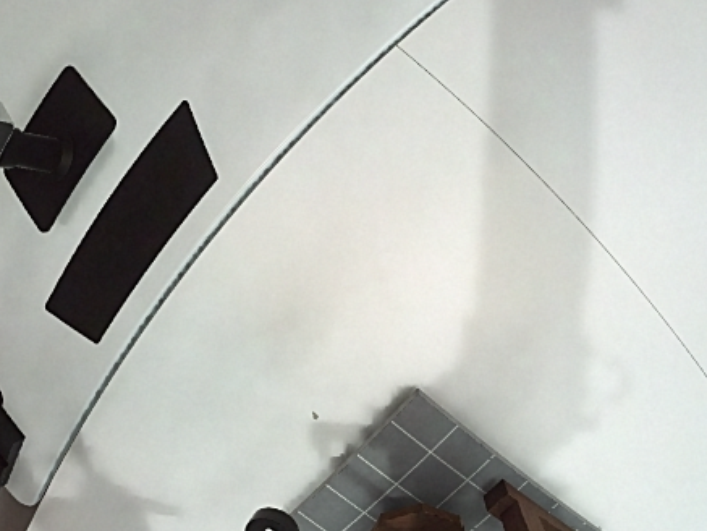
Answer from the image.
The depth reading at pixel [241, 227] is 26.6 cm.
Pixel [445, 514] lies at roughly 22.3 cm from the camera.
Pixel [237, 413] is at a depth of 27.4 cm.
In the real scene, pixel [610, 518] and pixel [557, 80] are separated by 31.5 cm, point to point.
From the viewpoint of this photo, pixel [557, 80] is 23.4 cm away.
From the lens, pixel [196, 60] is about 26.7 cm away.
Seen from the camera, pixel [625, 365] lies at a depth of 23.8 cm.
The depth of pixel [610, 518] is 24.4 cm.
